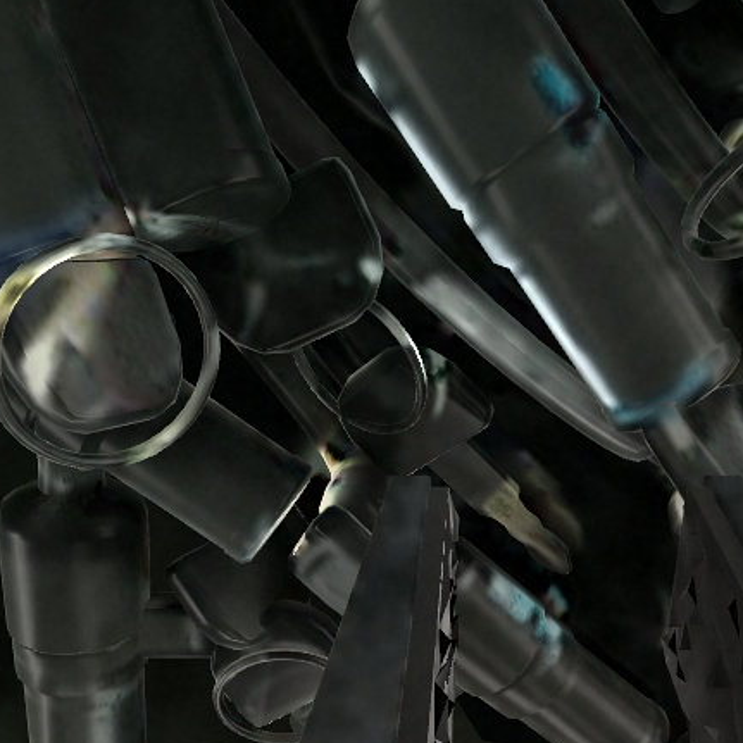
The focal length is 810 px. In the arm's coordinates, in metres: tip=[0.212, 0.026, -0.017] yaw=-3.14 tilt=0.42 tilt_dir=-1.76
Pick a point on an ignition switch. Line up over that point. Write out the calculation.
Ignition switch: pixel (83, 569)
Spot straight below the gripper: (511, 530)
Offset right in the picture ≈ -0.064 m
Offset up in the picture ≈ -0.004 m
Picture right, in the arm's axes = (cos(yaw), sin(yaw)) = (cos(-3.14), sin(-3.14)) = (-1.000, -0.002)
Picture up, in the arm's axes = (-sin(yaw), cos(yaw)) = (0.002, -1.000)
Move = offset right × picture right + offset up × picture up = -0.064 × (-1.000, -0.002) + (-0.004) × (0.002, -1.000) = (0.064, 0.004) m
Goal = tip + move = (0.212, 0.026) + (0.064, 0.004) = (0.276, 0.030) m
Distance to move = √(0.064² + 0.004²) = 0.064 m
Lined up to begin with (within 0.02 m)? 0.064 ≥ 0.02, so no
